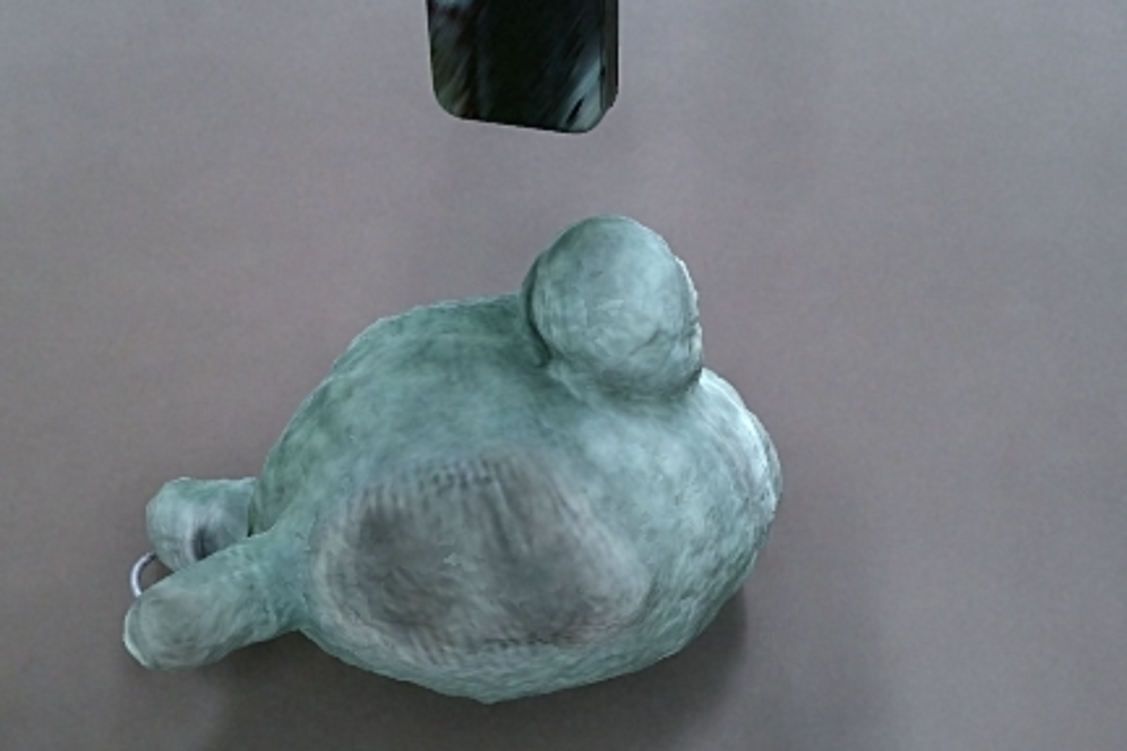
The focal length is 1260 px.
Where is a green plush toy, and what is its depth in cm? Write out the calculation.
Position in the image: (637, 473)
Endpoints: (154, 669), (730, 386)
Apparent size = √((730 - 154)² + (669 - 386)²) = 642 px
True size ≈ 10.5 cm
Distance = focal length × true size / apparent size = 1260 × 10.5 / 642 = 20.6 cm
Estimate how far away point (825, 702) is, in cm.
22.3
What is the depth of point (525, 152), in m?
0.38
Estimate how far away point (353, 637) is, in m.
0.20
